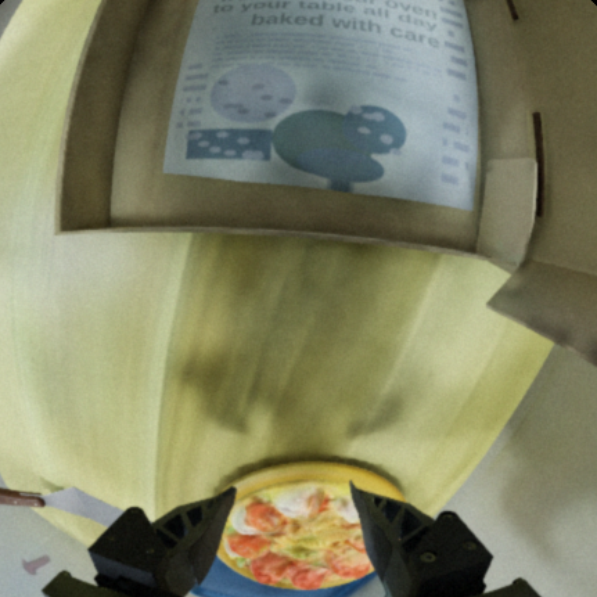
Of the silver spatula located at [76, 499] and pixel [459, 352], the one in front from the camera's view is pixel [459, 352].
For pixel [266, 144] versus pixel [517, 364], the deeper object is pixel [517, 364].
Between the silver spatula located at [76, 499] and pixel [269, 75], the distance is 46.9 centimeters.
